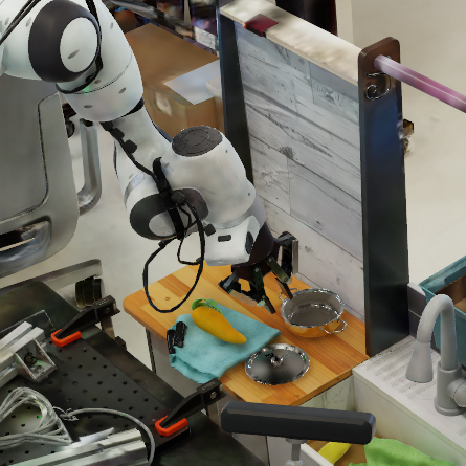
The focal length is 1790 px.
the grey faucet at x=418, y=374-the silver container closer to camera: the grey faucet
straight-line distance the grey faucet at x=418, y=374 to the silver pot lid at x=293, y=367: 0.31 m
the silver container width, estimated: 0.10 m
